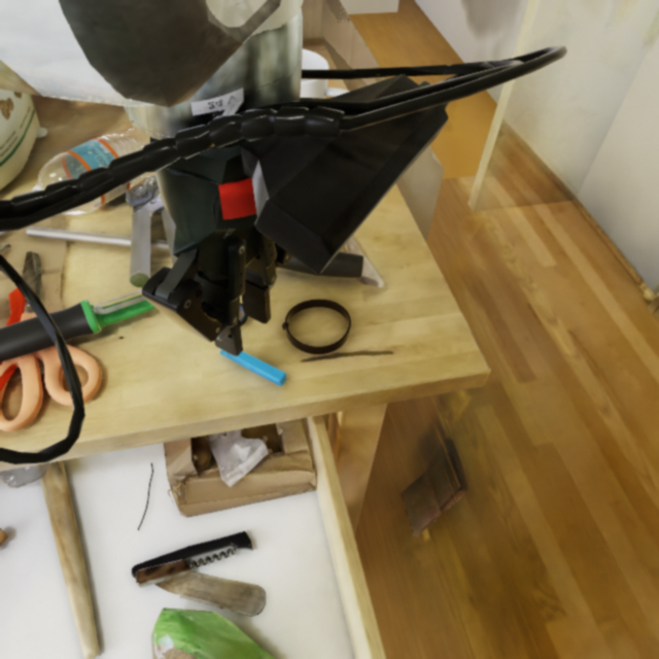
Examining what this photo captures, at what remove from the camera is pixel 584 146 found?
191.7 centimetres

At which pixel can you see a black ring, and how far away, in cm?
[296,310], 50.6 cm

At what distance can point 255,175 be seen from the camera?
0.817ft

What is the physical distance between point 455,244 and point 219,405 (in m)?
1.615

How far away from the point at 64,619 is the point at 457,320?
0.461 m

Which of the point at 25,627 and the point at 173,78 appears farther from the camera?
the point at 25,627

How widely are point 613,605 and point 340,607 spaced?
3.195 feet

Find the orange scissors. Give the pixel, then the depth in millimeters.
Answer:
(32, 383), 437 millimeters

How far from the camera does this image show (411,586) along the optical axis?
121.3cm

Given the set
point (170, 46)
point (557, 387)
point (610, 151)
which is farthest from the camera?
point (610, 151)

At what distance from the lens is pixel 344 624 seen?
0.522 metres

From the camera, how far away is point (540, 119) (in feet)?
5.858

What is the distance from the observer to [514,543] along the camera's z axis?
1.284 m

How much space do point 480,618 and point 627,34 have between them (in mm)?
1647

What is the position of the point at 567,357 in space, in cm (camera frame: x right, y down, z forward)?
(70.9, 8.4, 163.6)

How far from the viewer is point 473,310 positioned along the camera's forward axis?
173.6 centimetres

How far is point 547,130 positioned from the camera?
182.5 cm

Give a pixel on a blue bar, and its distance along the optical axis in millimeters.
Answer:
(280,376), 454 millimeters

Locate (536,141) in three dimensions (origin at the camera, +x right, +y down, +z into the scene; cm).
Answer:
(69.8, -63.3, 185.2)

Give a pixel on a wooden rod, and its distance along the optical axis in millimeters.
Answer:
(65, 534), 547 millimeters

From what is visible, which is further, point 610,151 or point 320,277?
point 610,151
